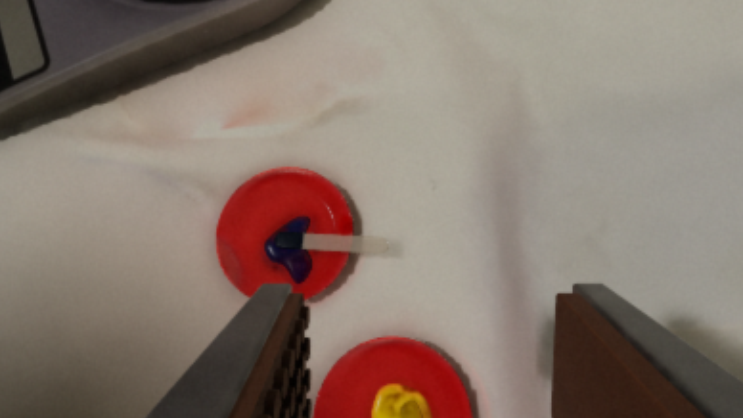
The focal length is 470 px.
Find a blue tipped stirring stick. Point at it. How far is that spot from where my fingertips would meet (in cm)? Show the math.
Where the fingertips would meet: at (432, 355), depth ≈ 7.1 cm
Blue tipped stirring stick: at (341, 242), depth ≈ 20.2 cm
Forward = object depth - fingertip depth = 20.2 - 7.1 = 13.1 cm
Right of the fingertips ≈ -2.5 cm
Down from the fingertips ≈ 0.7 cm
Total distance = sqrt(forward^2 + right^2 + down^2) = sqrt(13.1^2 + (-2.5)^2 + 0.7^2) = 13.4 cm
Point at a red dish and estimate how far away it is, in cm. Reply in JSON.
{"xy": [380, 380], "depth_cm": 19.1}
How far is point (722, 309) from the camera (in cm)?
17.7
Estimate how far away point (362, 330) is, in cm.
19.9
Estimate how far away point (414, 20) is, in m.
0.248
